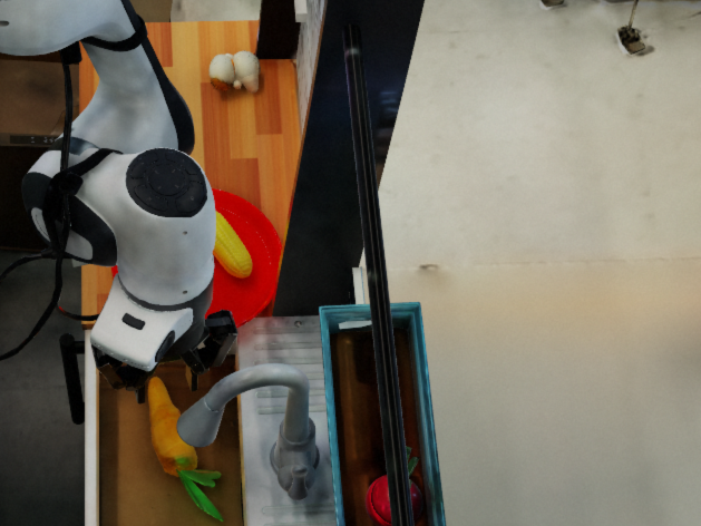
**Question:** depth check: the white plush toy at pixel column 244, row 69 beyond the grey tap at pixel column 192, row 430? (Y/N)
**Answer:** Y

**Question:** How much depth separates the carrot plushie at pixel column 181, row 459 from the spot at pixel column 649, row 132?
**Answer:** 0.90m

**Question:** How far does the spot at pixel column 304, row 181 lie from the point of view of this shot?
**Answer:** 1.56m

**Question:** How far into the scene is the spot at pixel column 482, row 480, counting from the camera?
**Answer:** 2.32m

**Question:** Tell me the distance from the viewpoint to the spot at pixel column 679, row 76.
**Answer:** 2.72m

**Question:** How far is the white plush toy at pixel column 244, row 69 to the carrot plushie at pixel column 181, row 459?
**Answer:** 0.45m

